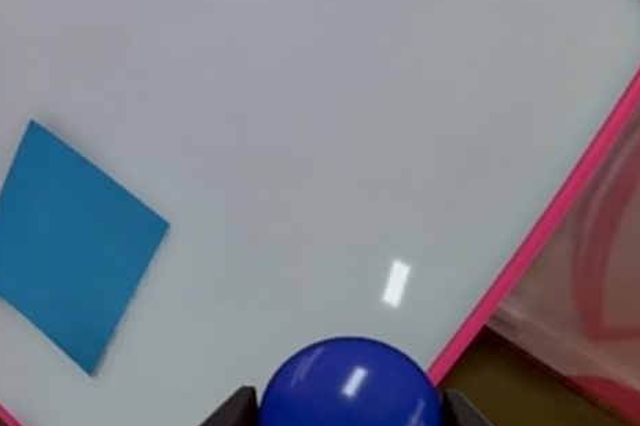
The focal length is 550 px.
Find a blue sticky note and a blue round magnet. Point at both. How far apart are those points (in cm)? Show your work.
Blue sticky note: pixel (37, 206), depth ≈ 19.3 cm
Blue round magnet: pixel (366, 397), depth ≈ 10.6 cm
Difference across the image ≈ 13.8 cm
Depth difference = 19.3 − 10.6 = 8.7 cm
Distance = √(difference across the image² + depth difference²) = √(13.8² + 8.7²) = 16.3 cm
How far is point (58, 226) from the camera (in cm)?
19.4
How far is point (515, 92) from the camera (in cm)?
16.0
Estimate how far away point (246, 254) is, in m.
0.18
